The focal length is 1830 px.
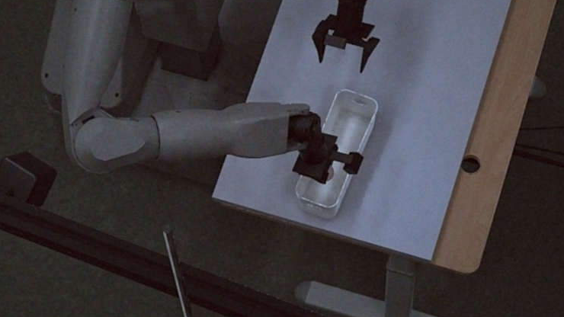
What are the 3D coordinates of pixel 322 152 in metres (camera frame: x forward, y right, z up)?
(3.826, 0.085, 0.012)

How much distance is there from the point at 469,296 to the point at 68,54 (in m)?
1.430

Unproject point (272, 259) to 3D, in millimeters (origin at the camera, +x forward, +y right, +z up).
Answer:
(4598, -24, -254)

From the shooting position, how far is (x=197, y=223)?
15.231ft

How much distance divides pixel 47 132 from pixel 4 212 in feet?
7.334

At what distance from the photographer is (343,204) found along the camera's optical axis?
3.988 metres

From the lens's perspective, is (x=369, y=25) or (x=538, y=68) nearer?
(x=369, y=25)

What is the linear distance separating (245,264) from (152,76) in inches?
20.71

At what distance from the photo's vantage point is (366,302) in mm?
4516

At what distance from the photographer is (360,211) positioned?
3981 mm

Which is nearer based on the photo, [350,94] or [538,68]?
[350,94]

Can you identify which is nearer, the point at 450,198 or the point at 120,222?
the point at 450,198

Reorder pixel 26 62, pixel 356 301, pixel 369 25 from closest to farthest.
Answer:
pixel 369 25
pixel 356 301
pixel 26 62

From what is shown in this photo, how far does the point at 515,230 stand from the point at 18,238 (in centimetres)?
125.8

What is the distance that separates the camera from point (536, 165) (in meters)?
4.676

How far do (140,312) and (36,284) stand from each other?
0.907 ft

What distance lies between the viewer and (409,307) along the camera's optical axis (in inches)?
171.67

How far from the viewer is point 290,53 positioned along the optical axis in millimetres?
4138

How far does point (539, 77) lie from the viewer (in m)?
4.775

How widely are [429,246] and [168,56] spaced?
35.50 inches

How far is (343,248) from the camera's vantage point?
181.25 inches

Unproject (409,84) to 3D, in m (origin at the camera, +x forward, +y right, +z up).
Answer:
(4.097, 0.286, 0.165)

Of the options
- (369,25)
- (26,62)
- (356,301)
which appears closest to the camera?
(369,25)
